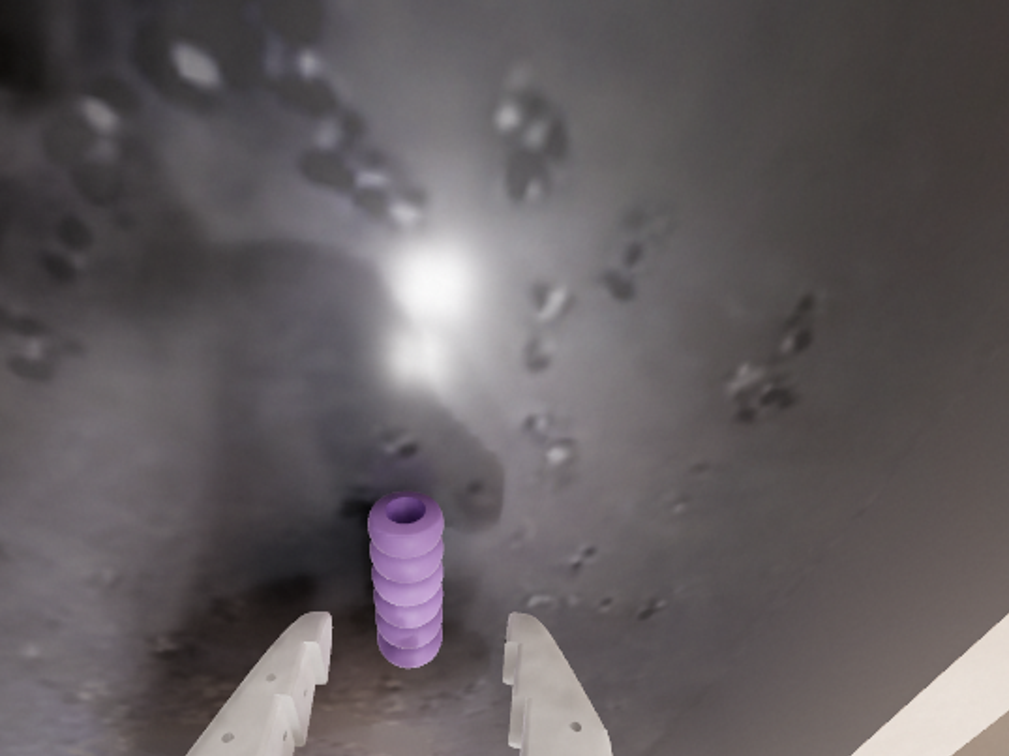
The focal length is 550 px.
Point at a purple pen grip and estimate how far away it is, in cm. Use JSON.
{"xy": [419, 616], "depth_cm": 10.7}
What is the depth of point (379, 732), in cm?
15.3
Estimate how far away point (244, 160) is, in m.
0.073
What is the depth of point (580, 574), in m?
0.128
